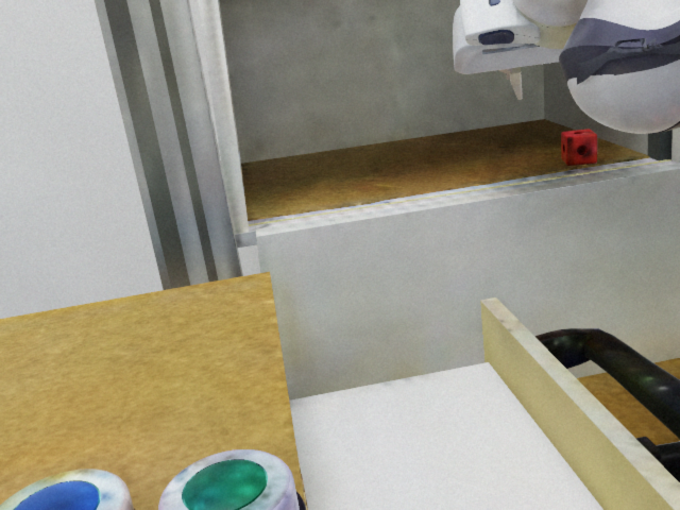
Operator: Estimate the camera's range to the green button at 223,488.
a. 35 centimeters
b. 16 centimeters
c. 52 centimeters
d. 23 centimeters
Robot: a.
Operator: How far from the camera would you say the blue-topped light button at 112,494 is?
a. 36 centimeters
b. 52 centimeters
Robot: a.
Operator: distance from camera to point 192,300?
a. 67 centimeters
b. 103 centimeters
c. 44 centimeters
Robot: a.
